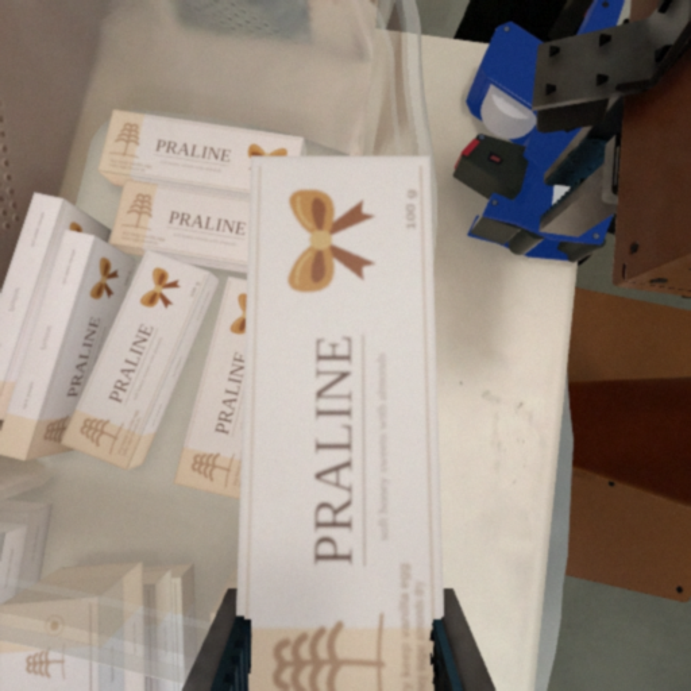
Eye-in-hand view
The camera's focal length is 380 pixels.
(1) Which is farther out, the flat box seen at column 150, row 339 or the white box seen at column 356, row 502?
A. the flat box
B. the white box
Solution: A. the flat box
(2) In this image, is the spot at column 603, row 525 over 100 centimetres away from the camera?
A. Yes
B. No
Solution: B. No
(3) Compared with the spot at column 31, row 286, is the spot at column 394, row 415 closer to the camera?
A. No
B. Yes
Solution: B. Yes
(4) Checking: how far is the spot at column 116, row 112 from my camera right now?
A. 55 centimetres
B. 100 centimetres
C. 30 centimetres
Solution: C. 30 centimetres
(5) What's the depth to the spot at column 72, row 186?
A. 63 centimetres
B. 90 centimetres
C. 44 centimetres
D. 31 centimetres
Solution: D. 31 centimetres
(6) Is distance camera to the spot at column 228, row 112 smaller than 50 centimetres?
A. Yes
B. No
Solution: A. Yes
